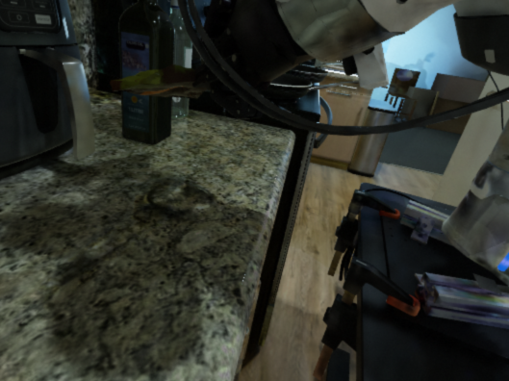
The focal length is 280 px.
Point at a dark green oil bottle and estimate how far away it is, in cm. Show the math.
Location: (137, 38)
Edge pixels: (118, 24), (172, 22)
Span in pixels = √((172 - 118)² + (24 - 22)²) = 54 px
Real span ≈ 8.7 cm
Depth = focal length · real span / span in pixels = 280 · 8.7 / 54 = 45.1 cm
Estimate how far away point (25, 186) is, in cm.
37.0
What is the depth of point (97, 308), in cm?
23.3
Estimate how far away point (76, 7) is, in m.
0.73
